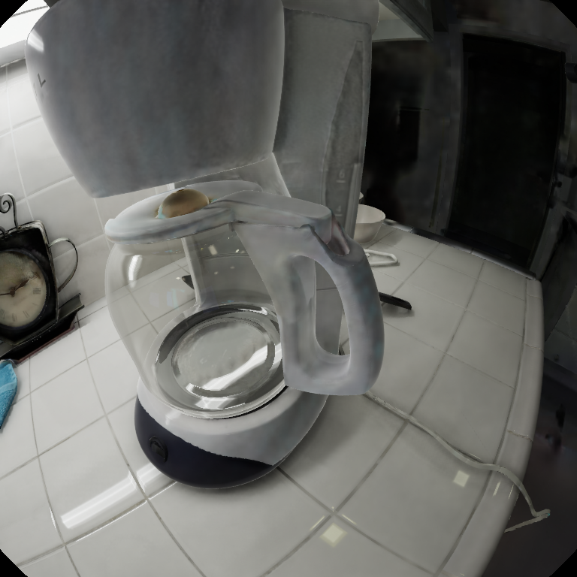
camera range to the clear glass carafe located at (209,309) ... 0.126 m
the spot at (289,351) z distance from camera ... 0.161 m
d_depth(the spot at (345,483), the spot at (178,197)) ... 0.032 m
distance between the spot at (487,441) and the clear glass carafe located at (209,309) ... 0.274 m
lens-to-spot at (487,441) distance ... 0.179 m
